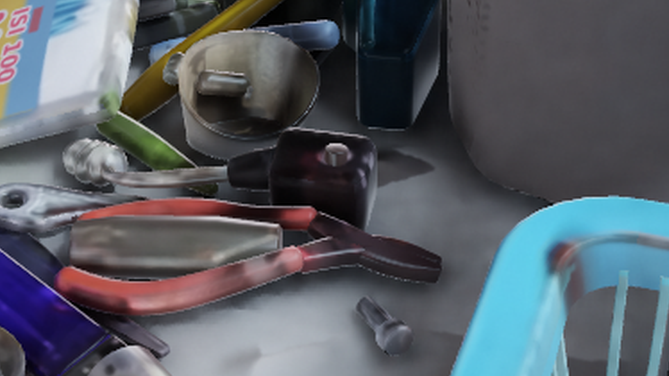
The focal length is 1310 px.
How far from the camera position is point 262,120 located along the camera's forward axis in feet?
1.61

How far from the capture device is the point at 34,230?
17.38 inches

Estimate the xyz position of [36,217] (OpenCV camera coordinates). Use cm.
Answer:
(-10.1, 1.0, 44.1)

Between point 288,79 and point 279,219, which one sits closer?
point 279,219

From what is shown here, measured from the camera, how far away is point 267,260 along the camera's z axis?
40.7 cm

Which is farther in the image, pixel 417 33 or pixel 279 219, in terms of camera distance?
pixel 417 33

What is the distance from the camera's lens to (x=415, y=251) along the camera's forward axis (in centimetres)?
42.4

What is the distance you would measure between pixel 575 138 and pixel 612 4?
5.3 centimetres

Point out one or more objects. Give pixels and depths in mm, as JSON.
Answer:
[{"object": "flat square white packet", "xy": [58, 83], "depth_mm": 467}, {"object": "red handled pliers", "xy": [383, 253], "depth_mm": 419}, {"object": "beige-grey hollow cylinder", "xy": [229, 115], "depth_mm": 491}]

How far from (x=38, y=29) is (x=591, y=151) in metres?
0.21

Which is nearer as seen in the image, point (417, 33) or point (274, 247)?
point (274, 247)

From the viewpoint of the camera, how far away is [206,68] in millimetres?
477

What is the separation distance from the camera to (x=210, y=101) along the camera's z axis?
0.48 m

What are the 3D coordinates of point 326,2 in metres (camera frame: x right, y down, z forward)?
(-0.003, -0.075, 0.529)

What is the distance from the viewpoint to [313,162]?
0.43 metres

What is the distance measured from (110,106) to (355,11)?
0.11 meters

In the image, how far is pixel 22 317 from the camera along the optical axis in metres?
0.41

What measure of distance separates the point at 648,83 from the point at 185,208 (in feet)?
0.51
